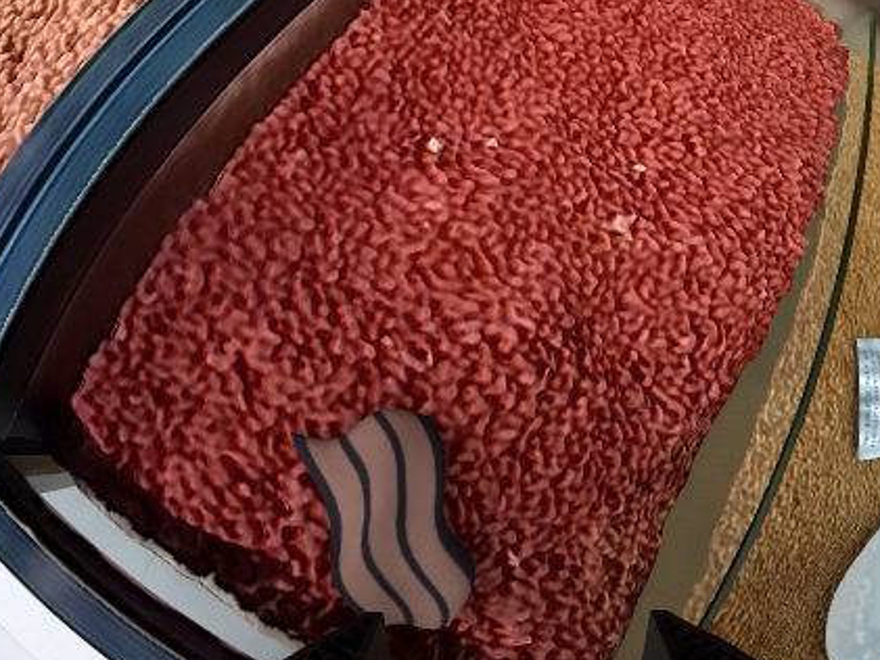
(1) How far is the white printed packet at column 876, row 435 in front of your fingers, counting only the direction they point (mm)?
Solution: Still 196 mm.
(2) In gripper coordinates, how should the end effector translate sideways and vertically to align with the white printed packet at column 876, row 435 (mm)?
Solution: To line the gripper up with the white printed packet at column 876, row 435 in its own frame, it should move 292 mm to the right and 28 mm down.
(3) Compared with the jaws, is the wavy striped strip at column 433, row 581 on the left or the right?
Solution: Left, I think.
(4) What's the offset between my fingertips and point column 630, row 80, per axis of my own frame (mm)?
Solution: I'd say 97 mm to the right, 258 mm up and 272 mm forward.
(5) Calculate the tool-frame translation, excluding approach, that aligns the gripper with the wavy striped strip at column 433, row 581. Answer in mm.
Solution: The alignment correction needed for the wavy striped strip at column 433, row 581 in gripper coordinates is 42 mm to the left and 60 mm down.
